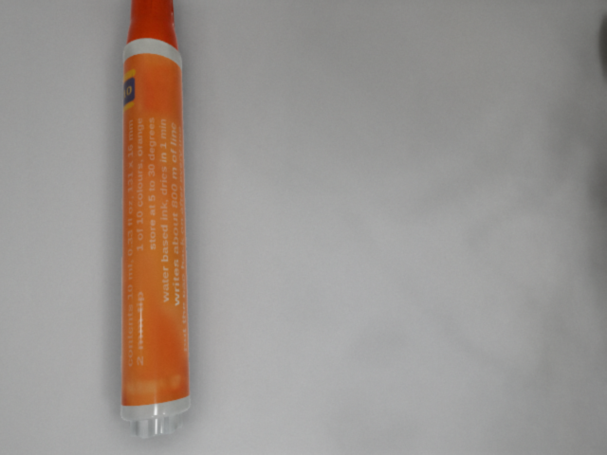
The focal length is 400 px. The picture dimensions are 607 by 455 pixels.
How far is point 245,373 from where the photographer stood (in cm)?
11.3

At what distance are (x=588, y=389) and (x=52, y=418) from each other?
161mm

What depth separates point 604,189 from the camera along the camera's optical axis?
15.8cm

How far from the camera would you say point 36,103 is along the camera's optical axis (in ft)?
0.390

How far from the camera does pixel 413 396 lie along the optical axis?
0.399 feet

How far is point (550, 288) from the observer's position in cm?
14.2

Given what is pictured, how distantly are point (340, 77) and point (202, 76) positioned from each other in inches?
1.89

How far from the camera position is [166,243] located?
10.2 cm

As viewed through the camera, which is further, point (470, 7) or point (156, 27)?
point (470, 7)

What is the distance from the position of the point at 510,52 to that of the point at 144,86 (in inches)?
5.65

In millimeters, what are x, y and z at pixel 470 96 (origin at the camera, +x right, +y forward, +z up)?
(64, 155, 50)

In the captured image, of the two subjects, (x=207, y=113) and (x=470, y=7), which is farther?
(x=470, y=7)

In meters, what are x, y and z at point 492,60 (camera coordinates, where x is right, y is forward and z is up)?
(0.076, 0.162, 0.067)

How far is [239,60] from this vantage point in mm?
137

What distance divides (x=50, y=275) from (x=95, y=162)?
34 millimetres

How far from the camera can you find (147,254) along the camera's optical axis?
0.099 m

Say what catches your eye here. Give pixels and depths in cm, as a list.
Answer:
- orange marker (154, 63): 11.2 cm

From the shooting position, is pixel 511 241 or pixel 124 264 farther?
pixel 511 241
